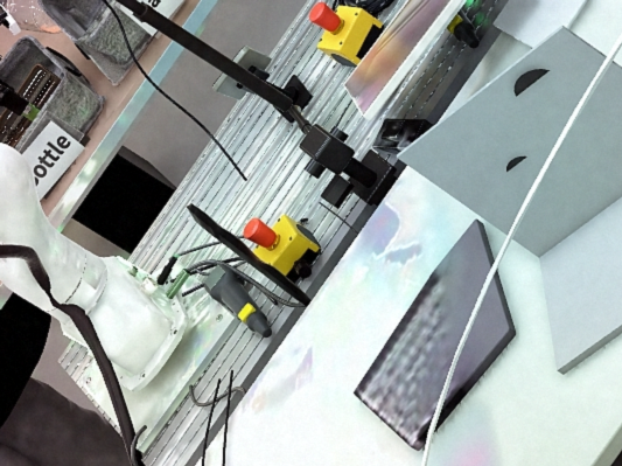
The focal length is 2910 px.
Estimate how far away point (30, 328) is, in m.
5.305
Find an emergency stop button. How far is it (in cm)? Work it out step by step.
Location: (353, 37)
Opposite edges: (324, 52), (356, 7)
Size in the image = sqrt((356 - 324)**2 + (52 - 7)**2) = 55 px
Physical size ~ 8.5 cm
Depth = focal length * physical size / size in the image = 2910 * 8.5 / 55 = 449.7 cm
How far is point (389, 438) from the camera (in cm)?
375.5
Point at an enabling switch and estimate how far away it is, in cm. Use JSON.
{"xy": [254, 320], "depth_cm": 418.5}
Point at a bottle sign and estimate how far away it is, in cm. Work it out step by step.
Location: (61, 147)
Opposite edges: (25, 139), (67, 169)
Size in the image = sqrt((67 - 25)**2 + (169 - 139)**2) = 52 px
Physical size ~ 8.2 cm
Depth = focal length * physical size / size in the image = 2910 * 8.2 / 52 = 458.9 cm
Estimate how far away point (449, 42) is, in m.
4.209
